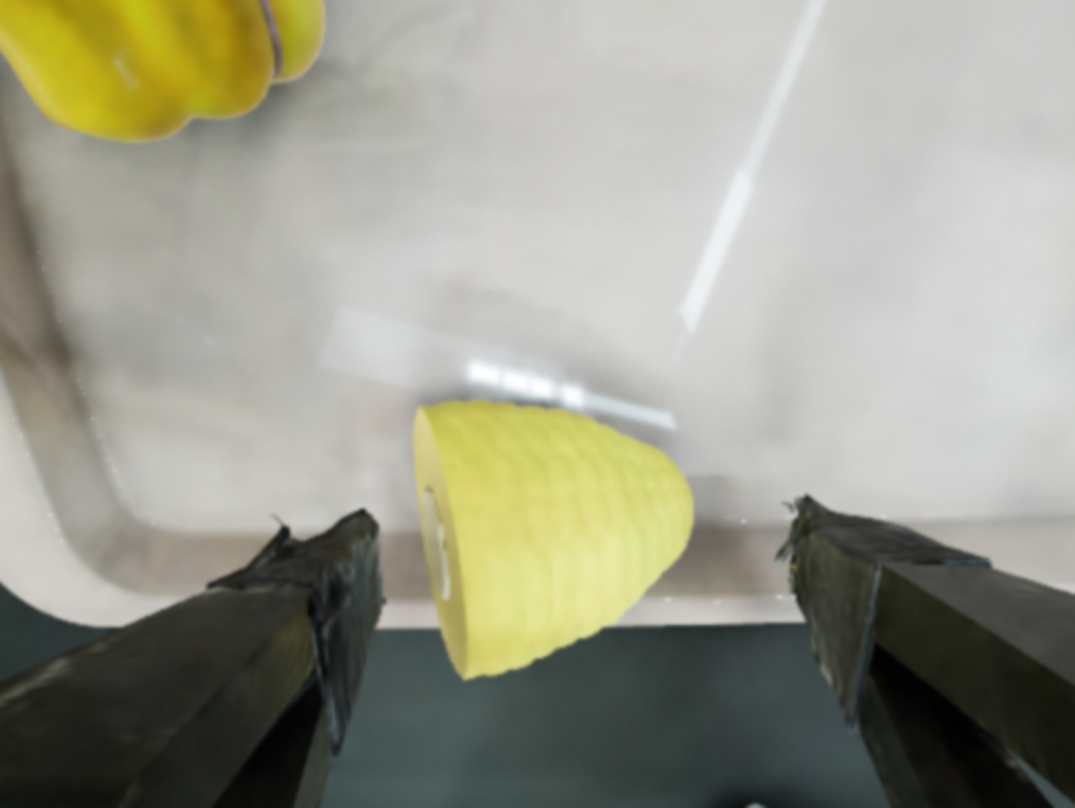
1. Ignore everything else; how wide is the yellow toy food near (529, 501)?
3.8 centimeters.
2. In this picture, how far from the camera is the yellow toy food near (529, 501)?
12.9 centimeters.
